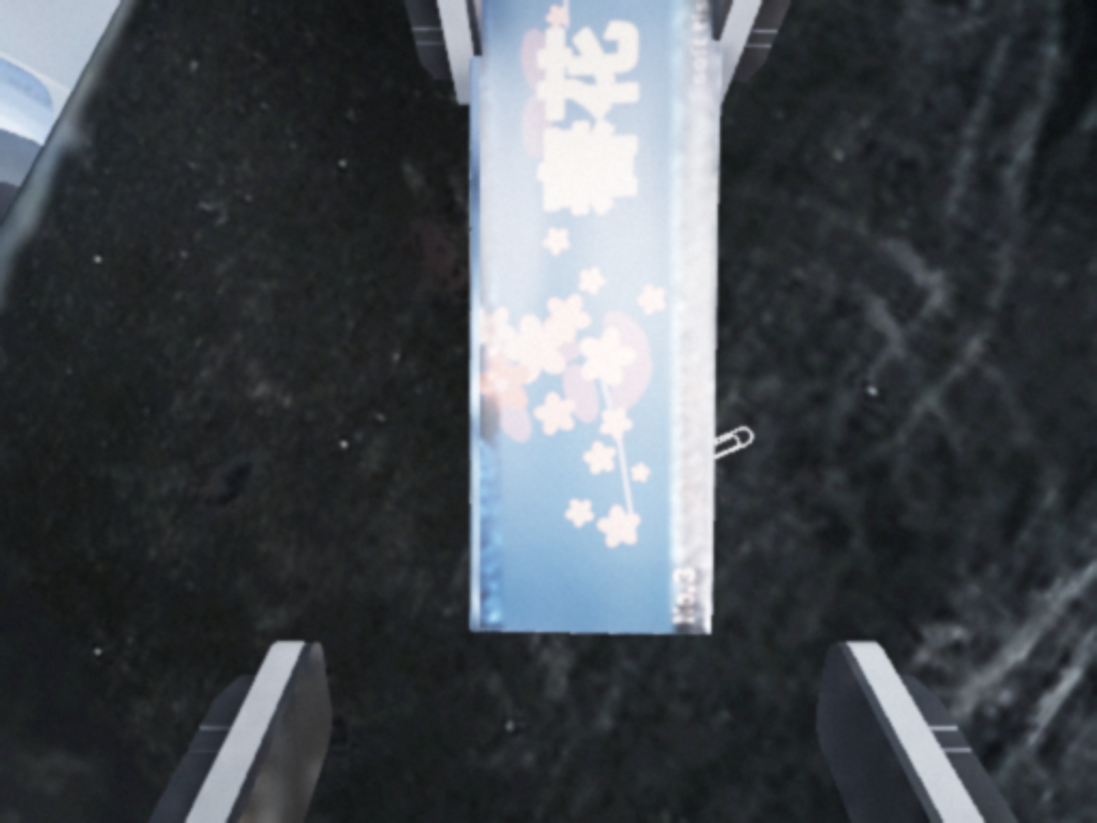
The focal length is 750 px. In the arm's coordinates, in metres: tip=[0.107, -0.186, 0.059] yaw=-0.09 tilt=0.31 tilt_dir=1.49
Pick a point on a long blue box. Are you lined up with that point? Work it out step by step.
Long blue box: at (562, 140)
Going straight down, the gripper lands at: (570, 614)
Gap right in the picture ~ -0.003 m
Gap up in the picture ~ 0.096 m
Picture right, in the arm's axes = (cos(yaw), sin(yaw)) = (cos(-0.09), sin(-0.09)) = (0.996, -0.090)
Picture up, in the arm's axes = (-sin(yaw), cos(yaw)) = (0.090, 0.996)
Move = gap right * picture right + gap up * picture up = -0.003 * (0.996, -0.090) + 0.096 * (0.090, 0.996) = (0.006, 0.096) m
Target = tip + move = (0.107, -0.186) + (0.006, 0.096) = (0.113, -0.090) m
Distance to move = sqrt(0.006**2 + 0.096**2) = 0.096 m
Lined up (within 0.02 m)? 0.096 >= 0.02, so no
